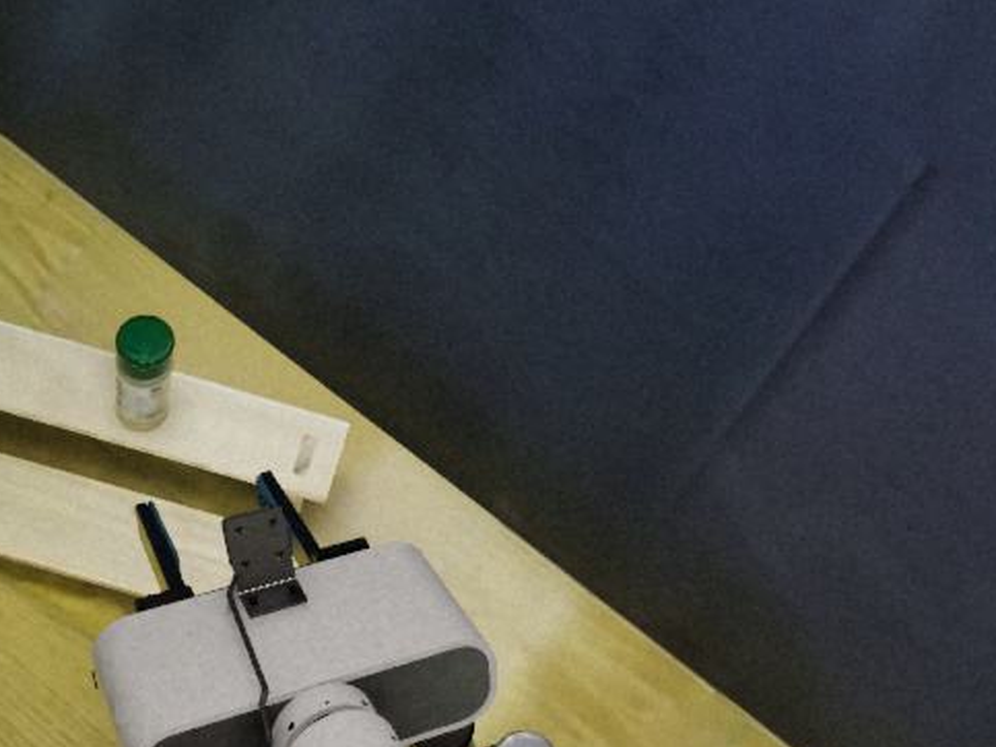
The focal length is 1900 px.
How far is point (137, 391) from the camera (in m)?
1.185
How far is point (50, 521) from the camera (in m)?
1.258
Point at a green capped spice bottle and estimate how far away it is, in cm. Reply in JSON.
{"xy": [147, 409], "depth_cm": 120.8}
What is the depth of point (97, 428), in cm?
123.2
